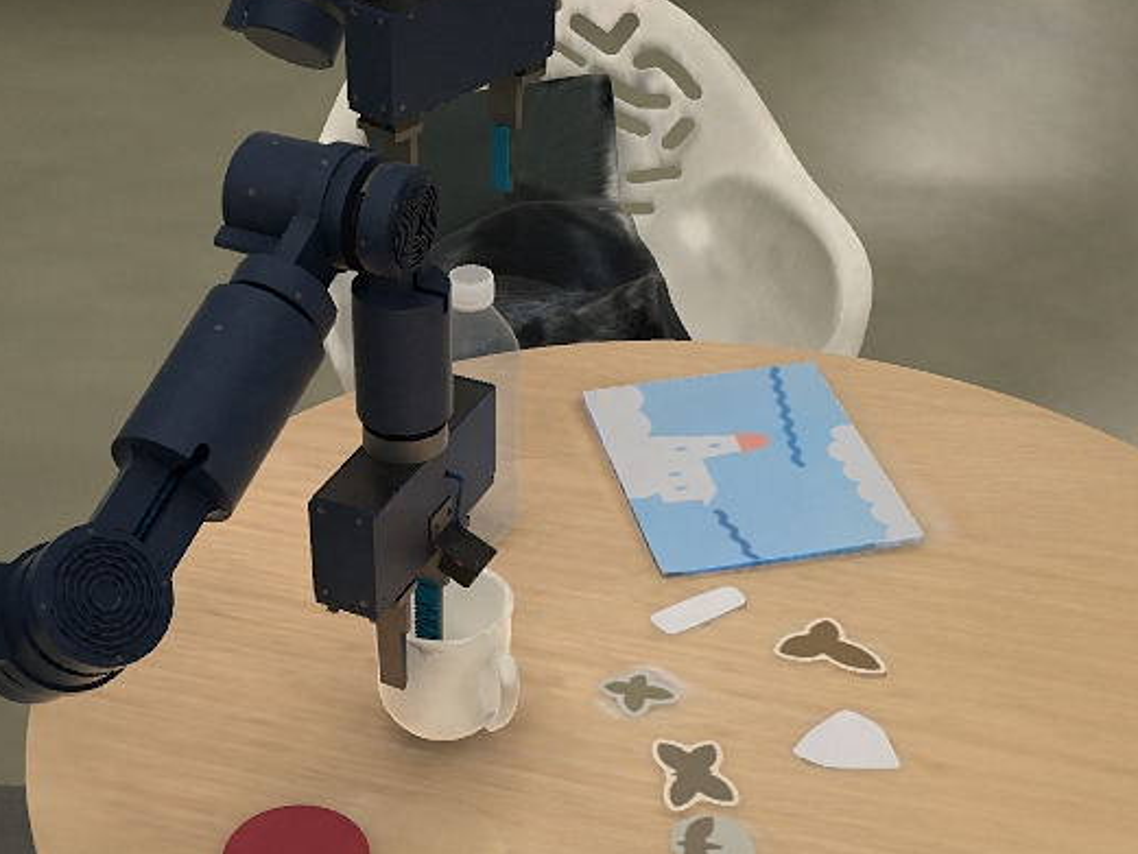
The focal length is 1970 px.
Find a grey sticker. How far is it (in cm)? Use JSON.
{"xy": [706, 848], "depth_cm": 122.9}
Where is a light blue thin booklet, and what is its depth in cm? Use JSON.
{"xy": [724, 448], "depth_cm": 159.4}
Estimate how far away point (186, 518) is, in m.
1.01
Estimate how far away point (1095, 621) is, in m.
1.40
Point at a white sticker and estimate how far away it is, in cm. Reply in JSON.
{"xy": [846, 750], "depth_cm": 129.7}
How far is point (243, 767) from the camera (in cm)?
131.4
